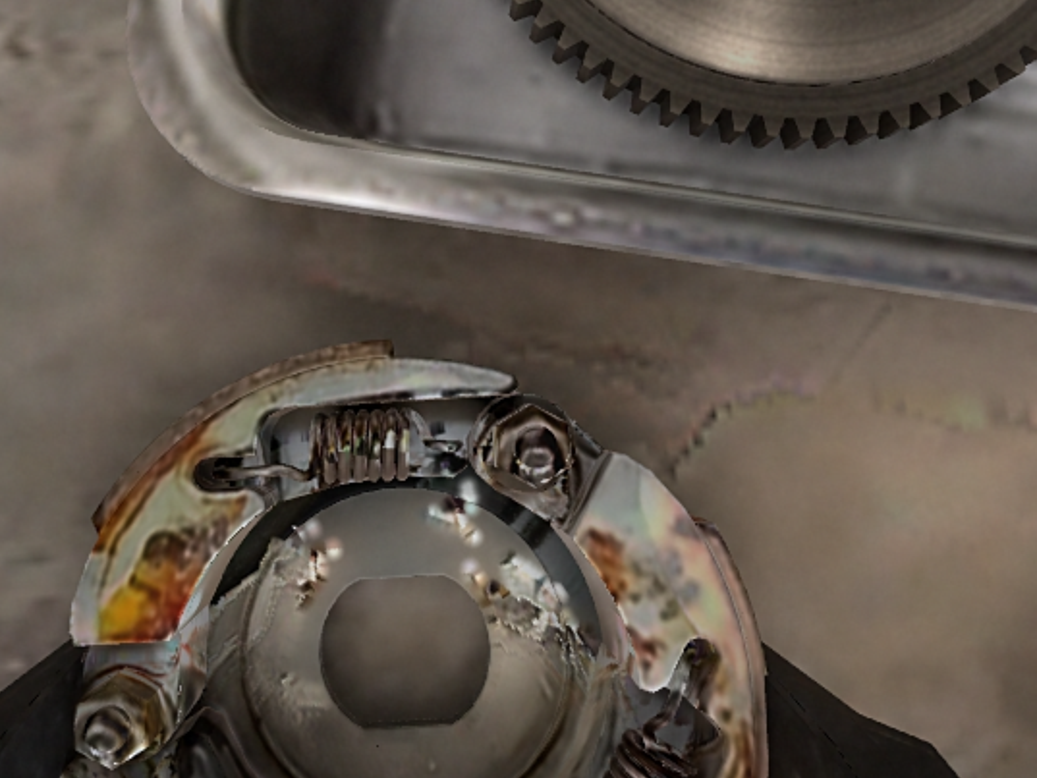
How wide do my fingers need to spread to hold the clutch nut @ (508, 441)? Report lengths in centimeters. approximately 1.4 cm
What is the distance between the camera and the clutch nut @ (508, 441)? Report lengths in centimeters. approximately 10.3 cm
